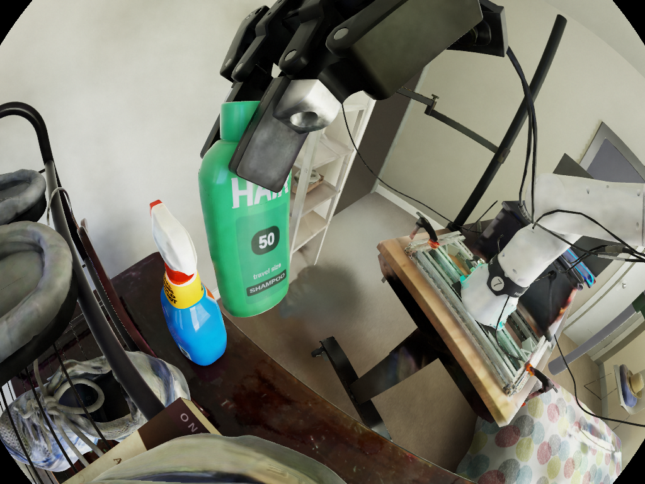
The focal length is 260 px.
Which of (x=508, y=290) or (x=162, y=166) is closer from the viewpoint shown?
(x=508, y=290)

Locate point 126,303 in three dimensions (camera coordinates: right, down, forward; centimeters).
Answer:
(-38.8, 12.2, 40.3)

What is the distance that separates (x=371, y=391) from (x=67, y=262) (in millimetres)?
1038

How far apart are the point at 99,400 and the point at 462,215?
102.5 centimetres

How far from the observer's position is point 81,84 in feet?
1.003

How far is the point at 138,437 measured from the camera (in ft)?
0.208

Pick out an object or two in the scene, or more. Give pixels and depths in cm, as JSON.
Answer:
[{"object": "blue spray bottle", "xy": [198, 322], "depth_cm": 30.8}, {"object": "green bottle", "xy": [264, 261], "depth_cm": 11.2}]

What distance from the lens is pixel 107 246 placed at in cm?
60.1

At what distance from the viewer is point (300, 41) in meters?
0.068

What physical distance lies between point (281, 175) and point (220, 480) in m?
0.096

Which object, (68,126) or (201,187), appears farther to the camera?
(68,126)

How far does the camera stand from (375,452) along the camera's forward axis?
0.341 m

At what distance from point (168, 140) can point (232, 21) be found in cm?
38.1

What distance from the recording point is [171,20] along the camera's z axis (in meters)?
0.375

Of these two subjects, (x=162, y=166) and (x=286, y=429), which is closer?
(x=286, y=429)

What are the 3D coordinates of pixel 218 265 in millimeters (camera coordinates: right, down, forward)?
(-44, 10, 104)

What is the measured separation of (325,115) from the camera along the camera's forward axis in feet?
0.257

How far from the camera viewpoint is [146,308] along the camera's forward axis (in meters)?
0.414
